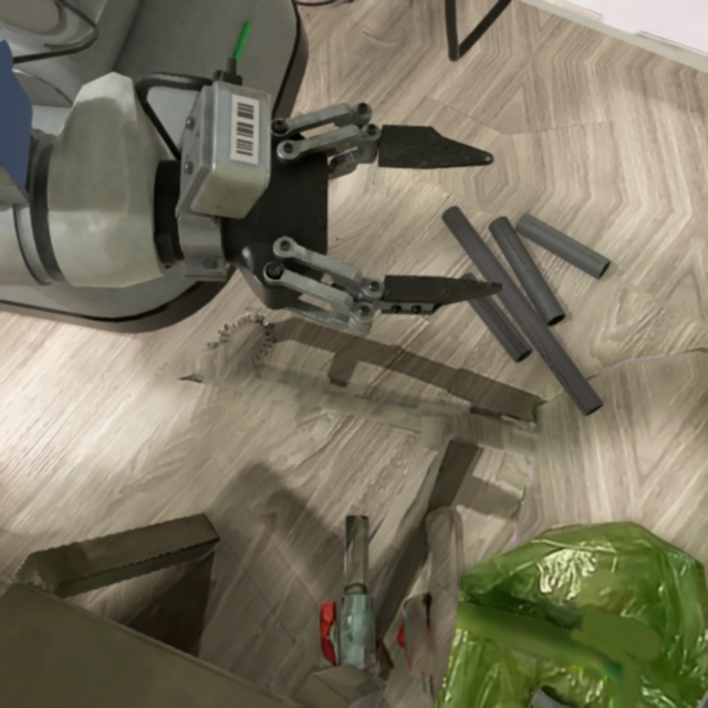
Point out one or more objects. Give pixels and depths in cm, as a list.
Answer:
- long gray pipe [583, 387]: 80.4 cm
- short gray pipe [509, 339]: 84.4 cm

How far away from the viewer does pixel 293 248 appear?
1.063ft

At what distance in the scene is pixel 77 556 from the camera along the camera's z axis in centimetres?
71.9

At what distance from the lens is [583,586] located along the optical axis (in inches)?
29.65

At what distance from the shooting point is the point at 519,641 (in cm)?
74.7

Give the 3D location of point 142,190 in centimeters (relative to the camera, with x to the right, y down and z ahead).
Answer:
(-9.5, -7.3, 31.2)

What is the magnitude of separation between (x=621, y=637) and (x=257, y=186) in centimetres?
66.0

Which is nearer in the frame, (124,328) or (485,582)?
(485,582)

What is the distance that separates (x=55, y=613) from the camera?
0.65 m

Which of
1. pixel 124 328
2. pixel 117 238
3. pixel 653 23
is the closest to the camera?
pixel 117 238

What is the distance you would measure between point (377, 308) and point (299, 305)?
0.131ft

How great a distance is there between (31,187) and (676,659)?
2.385 ft

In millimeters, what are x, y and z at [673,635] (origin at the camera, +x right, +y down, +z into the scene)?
(329, 290, 719)

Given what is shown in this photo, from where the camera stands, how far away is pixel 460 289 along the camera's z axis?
0.34 m

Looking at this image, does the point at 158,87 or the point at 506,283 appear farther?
the point at 506,283

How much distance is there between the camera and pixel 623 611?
2.414ft

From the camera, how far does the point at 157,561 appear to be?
79.0 centimetres

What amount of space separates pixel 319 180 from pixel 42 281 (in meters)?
0.14
